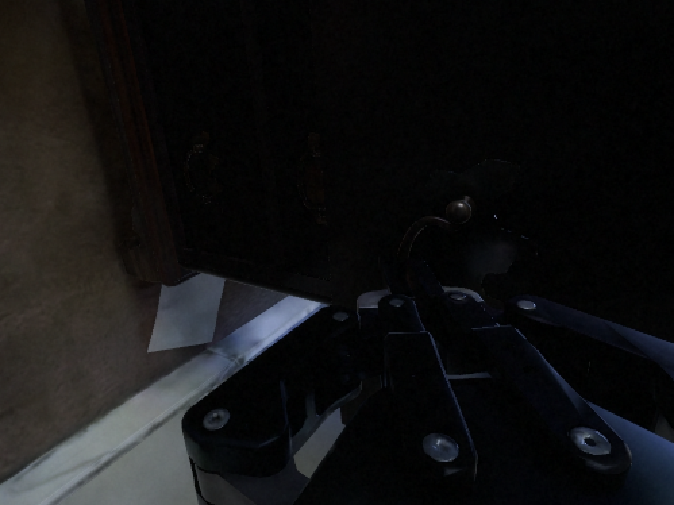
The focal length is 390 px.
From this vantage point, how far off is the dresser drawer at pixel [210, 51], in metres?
0.400 metres

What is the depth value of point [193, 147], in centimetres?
44.8 centimetres

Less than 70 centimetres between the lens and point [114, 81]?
yes

